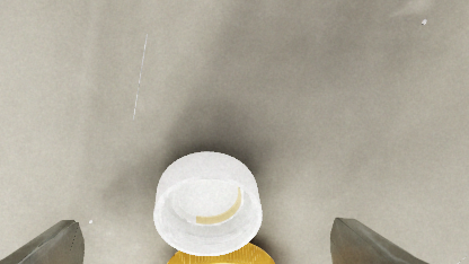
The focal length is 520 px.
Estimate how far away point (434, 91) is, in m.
0.137
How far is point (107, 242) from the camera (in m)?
0.172
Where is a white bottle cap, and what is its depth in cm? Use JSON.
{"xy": [226, 210], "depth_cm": 16.0}
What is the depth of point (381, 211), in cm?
16.1
